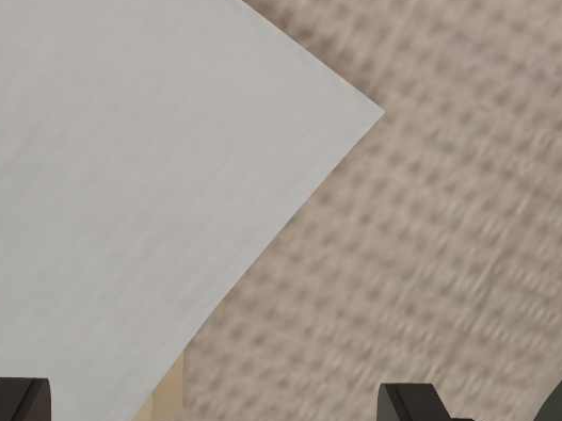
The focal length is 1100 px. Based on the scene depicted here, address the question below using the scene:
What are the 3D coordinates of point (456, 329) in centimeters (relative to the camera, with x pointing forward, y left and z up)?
(40.8, -6.5, -4.4)

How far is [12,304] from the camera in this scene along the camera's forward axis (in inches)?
14.47

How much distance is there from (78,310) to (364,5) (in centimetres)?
13.9

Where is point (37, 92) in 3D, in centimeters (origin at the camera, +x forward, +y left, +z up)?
(34.0, 7.6, 3.7)

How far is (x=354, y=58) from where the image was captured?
1.177 feet

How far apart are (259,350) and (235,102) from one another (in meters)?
0.096

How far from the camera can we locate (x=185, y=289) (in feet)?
1.237

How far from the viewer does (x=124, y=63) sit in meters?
0.342

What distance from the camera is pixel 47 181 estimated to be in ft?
1.157

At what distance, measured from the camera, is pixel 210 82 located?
1.145 feet

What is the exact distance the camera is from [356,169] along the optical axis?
37.5 centimetres

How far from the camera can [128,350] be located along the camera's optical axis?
38.3cm

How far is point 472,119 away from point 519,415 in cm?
12.5

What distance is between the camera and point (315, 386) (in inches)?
16.03

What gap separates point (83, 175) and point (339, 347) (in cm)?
11.6

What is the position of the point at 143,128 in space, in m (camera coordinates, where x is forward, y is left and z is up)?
(0.351, 0.044, 0.026)
